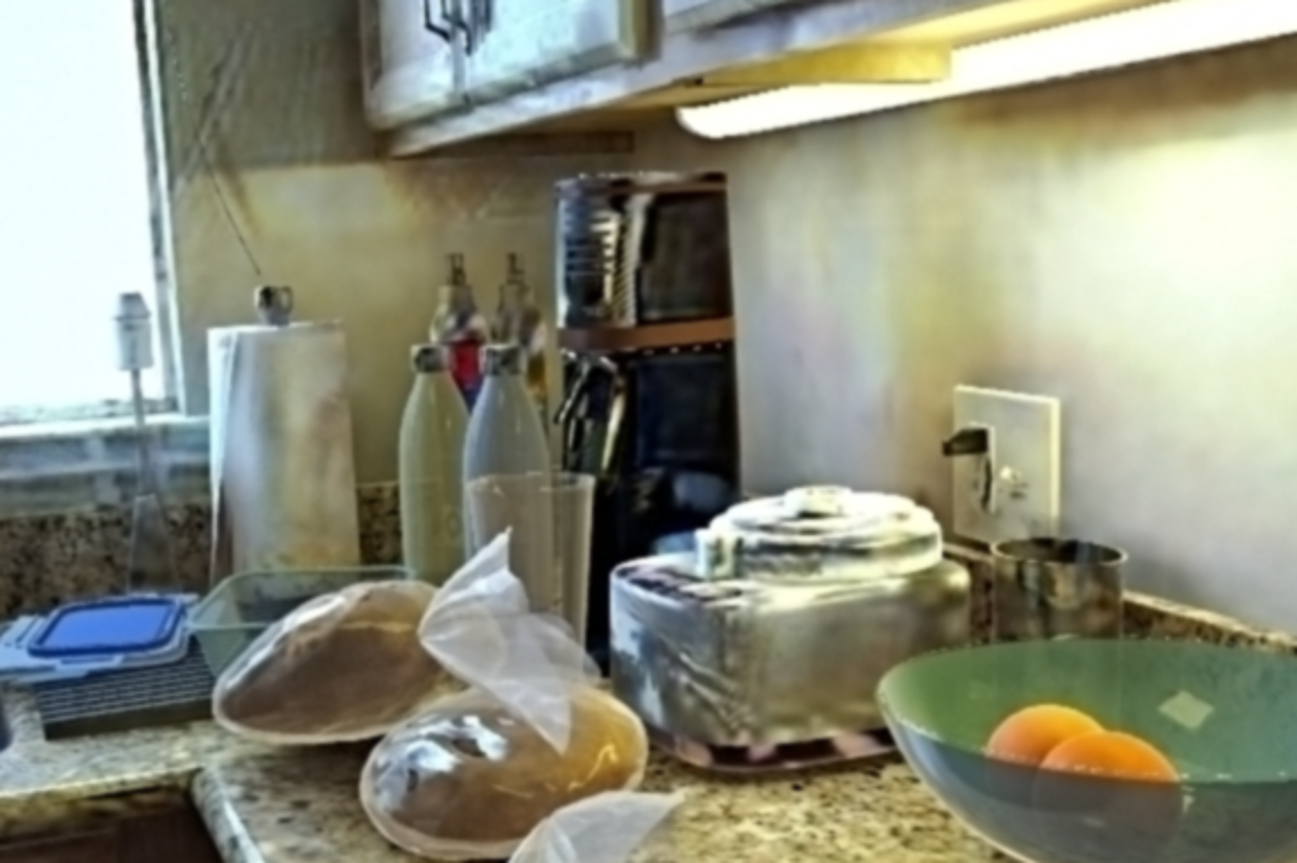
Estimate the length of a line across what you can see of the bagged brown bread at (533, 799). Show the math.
True size: about 15.3 cm
Endpoints: (450, 860), (641, 721)
Apparent size = sqrt((641 - 450)^2 + (860 - 721)^2) = 236 px
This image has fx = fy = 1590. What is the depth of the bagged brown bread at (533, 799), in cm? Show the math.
Distance = focal length * true size / apparent size = 1590 * 15.3 / 236 = 103.1 cm
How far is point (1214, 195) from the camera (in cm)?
104.3
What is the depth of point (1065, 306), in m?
1.190
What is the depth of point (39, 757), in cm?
122.5
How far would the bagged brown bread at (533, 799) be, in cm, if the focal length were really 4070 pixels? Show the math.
Distance = focal length * true size / apparent size = 4070 * 15.3 / 236 = 263.9 cm
